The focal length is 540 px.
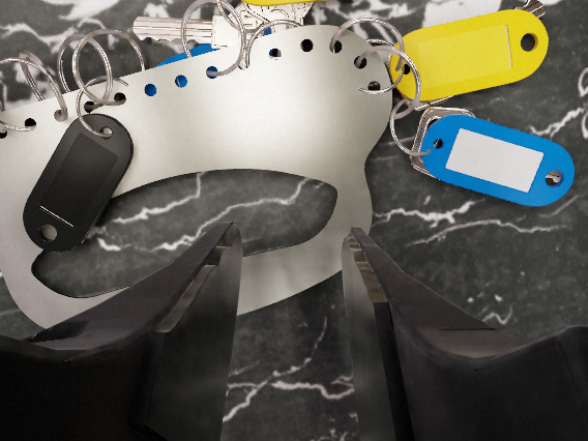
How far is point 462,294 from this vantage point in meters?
0.181

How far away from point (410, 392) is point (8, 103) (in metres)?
0.160

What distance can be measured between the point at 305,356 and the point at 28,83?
127 millimetres

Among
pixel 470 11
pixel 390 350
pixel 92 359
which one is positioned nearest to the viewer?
pixel 92 359

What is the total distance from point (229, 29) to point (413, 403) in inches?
5.02

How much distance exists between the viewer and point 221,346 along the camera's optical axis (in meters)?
0.119

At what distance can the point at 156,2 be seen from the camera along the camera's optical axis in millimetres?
169

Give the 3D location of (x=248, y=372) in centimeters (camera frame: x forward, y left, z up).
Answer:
(18.9, 1.5, -5.2)

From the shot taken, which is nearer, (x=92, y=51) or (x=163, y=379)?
(x=163, y=379)

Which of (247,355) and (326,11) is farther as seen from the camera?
(247,355)

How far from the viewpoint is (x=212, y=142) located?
0.169 metres

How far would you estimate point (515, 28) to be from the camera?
0.527 ft

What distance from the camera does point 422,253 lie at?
0.589ft

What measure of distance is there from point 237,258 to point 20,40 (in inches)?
4.14

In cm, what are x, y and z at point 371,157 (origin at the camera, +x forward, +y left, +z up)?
(17.5, -2.5, 2.0)

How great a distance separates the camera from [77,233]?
0.175 m

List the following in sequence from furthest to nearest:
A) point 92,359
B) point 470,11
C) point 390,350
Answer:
1. point 470,11
2. point 390,350
3. point 92,359

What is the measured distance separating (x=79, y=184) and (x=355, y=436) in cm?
12.6

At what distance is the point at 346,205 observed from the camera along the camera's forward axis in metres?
0.172

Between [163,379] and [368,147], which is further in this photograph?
[368,147]

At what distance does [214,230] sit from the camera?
134 mm

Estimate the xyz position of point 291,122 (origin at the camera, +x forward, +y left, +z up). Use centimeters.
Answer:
(16.7, 0.1, 3.0)

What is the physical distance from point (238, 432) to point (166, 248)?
70 millimetres
